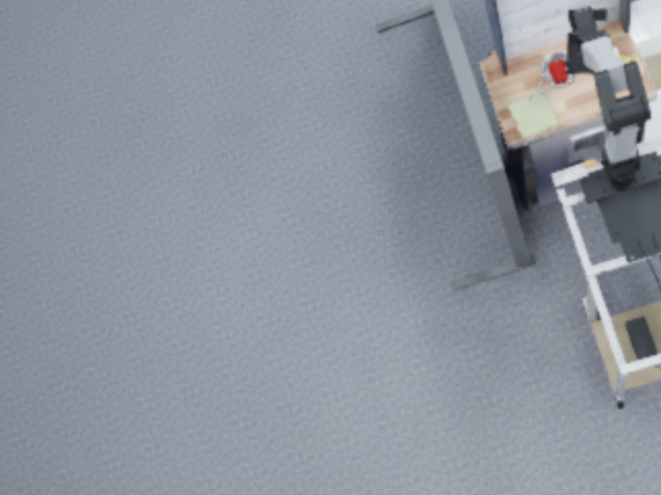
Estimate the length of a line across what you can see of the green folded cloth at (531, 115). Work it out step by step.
Real size ≈ 10.4 cm
Opposite edges: (515, 123), (552, 107)
Size in the image = √((552 - 515)² + (123 - 107)²) = 40 px
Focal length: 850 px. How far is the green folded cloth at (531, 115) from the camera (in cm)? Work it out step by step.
Distance = focal length · real size / size in the image = 850 · 10.4 / 40 = 221.0 cm
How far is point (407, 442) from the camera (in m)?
2.695
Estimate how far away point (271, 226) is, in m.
2.985
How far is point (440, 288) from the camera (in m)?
2.804
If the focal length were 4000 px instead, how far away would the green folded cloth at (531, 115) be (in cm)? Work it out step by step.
Distance = focal length · real size / size in the image = 4000 · 10.4 / 40 = 1040.0 cm
